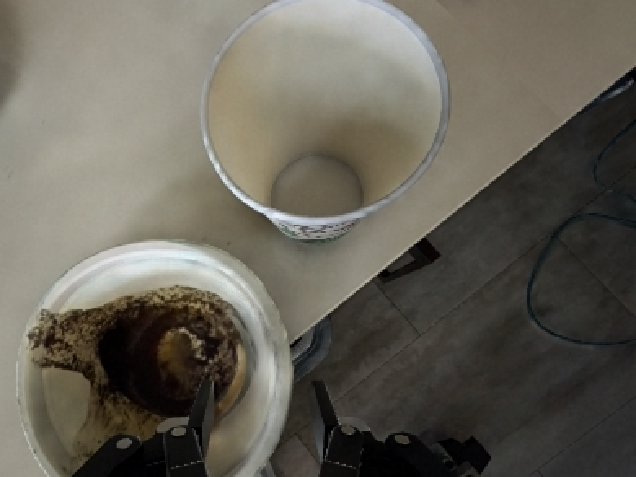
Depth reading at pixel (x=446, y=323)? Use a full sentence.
From where the picture was taken, pixel (x=446, y=323) is about 108.6 centimeters away.
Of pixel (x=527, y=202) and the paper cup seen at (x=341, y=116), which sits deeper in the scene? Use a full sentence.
From the camera's viewpoint, the farther of pixel (x=527, y=202) and the paper cup seen at (x=341, y=116) is pixel (x=527, y=202).
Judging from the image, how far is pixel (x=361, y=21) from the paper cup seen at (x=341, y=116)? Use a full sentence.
As the crow flies, pixel (x=361, y=21) to the paper cup seen at (x=341, y=116) is 5.7 centimeters.
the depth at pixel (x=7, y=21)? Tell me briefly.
Pixel (x=7, y=21) sits 27.8 centimeters from the camera.
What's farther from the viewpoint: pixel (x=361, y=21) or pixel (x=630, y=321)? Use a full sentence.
Of pixel (x=361, y=21) and pixel (x=630, y=321), the camera is farther from pixel (x=630, y=321).
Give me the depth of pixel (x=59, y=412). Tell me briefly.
Pixel (x=59, y=412) is at a depth of 17.6 centimeters.
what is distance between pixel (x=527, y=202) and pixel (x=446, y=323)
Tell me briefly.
distance from pixel (x=527, y=202) to pixel (x=446, y=323) is roughly 41.3 centimeters
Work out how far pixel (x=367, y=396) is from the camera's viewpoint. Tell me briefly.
The depth at pixel (x=367, y=396) is 103.2 centimeters.
